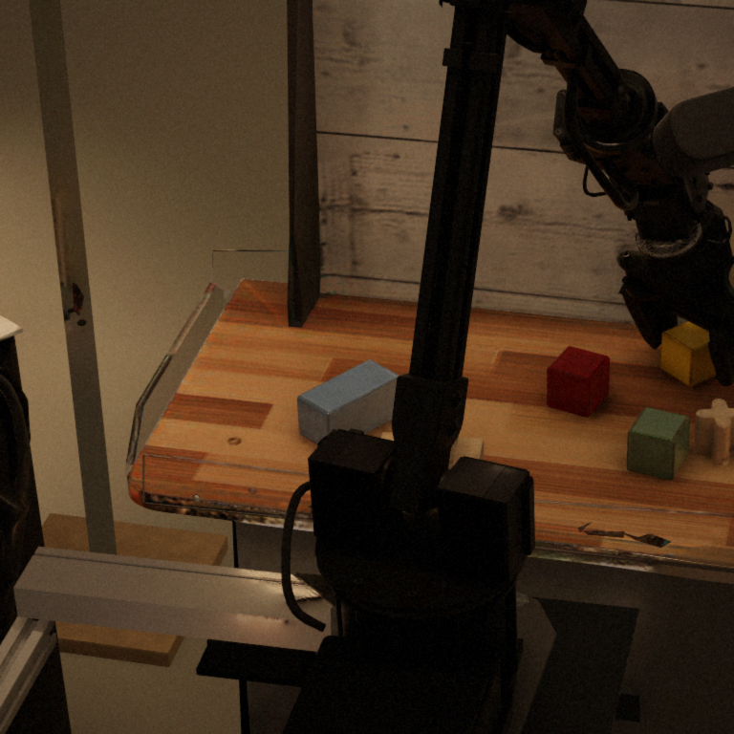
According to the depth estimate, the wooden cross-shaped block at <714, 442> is 5 feet from the camera.
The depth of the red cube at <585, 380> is 5 feet.
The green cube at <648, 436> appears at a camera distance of 5 feet.
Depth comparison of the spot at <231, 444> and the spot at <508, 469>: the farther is the spot at <231, 444>.
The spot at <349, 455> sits 4 feet from the camera.
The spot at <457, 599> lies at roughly 4 feet from the camera.
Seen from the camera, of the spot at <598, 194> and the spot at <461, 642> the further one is the spot at <598, 194>.
